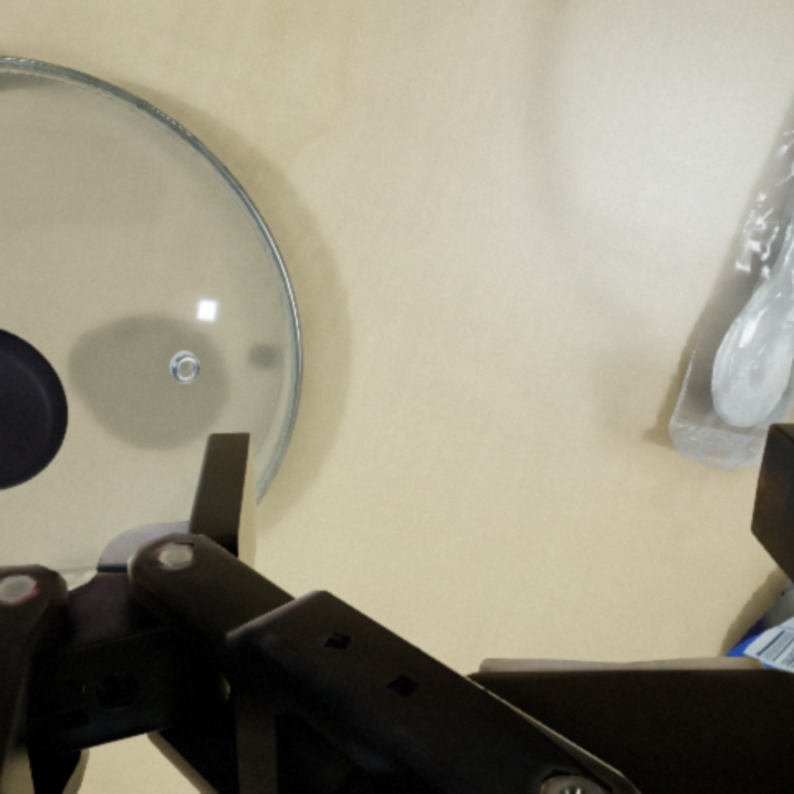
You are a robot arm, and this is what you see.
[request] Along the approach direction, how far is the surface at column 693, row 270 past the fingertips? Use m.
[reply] 0.200 m
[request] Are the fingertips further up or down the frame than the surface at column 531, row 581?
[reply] up
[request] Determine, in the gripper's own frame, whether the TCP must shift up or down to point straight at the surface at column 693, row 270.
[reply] down
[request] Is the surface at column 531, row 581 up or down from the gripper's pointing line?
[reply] down
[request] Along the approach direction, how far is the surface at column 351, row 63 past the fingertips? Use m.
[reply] 0.194 m
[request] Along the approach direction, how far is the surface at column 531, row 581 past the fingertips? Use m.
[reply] 0.190 m
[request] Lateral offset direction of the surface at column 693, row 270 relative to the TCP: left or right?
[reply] right
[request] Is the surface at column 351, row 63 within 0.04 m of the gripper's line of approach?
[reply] no
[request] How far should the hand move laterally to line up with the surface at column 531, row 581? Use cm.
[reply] right 6.6 cm
